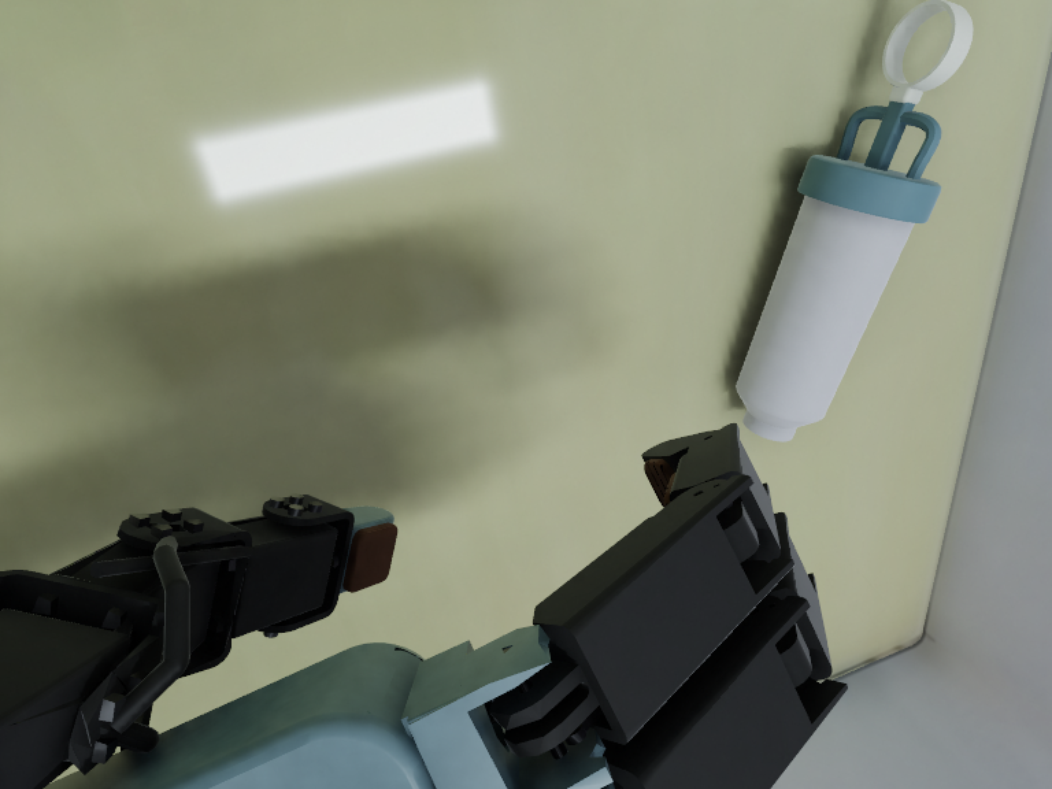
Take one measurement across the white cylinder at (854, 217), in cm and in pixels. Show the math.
Actual span ≈ 5.1 cm
Opposite edges: (797, 187), (905, 244)
Span in the image = √((905 − 797)² + (244 − 187)²) = 122 px
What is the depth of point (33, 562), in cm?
27.1
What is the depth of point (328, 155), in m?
0.239
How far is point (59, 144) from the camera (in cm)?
21.2
